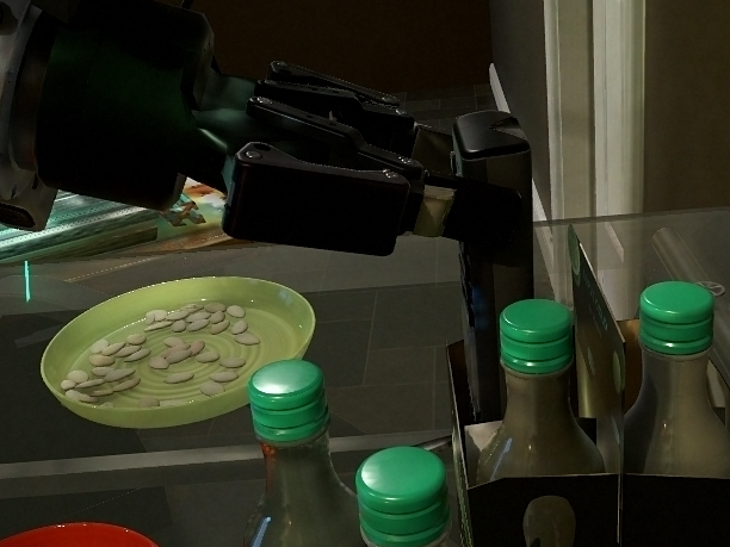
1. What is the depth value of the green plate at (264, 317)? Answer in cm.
71.5
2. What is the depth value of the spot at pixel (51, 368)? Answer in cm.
65.6
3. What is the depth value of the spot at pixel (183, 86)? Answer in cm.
33.6
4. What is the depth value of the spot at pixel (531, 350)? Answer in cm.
32.7
